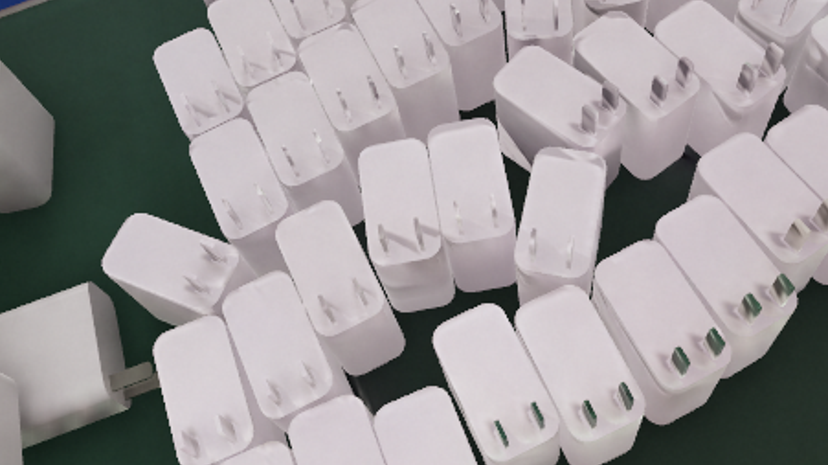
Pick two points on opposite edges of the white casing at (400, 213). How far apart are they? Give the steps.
True size ≈ 7.0 cm
Edges: (386, 143), (420, 310)
Size in pixels = √((420 - 386)² + (310 - 143)²) = 170 px
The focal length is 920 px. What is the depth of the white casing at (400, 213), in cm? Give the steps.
Depth = focal length × true size / size in pixels = 920 × 7.0 / 170 = 37.9 cm
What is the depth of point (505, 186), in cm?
34.1
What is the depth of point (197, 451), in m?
0.304
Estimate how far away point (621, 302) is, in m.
0.314
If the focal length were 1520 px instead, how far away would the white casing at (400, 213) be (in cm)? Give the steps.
Depth = focal length × true size / size in pixels = 1520 × 7.0 / 170 = 62.6 cm
